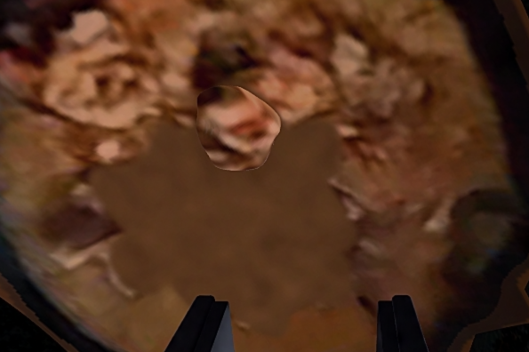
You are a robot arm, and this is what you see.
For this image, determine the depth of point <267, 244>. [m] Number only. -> 0.220
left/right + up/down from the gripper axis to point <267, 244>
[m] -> 0.023 to the left; 0.026 down
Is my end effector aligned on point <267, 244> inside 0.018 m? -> no
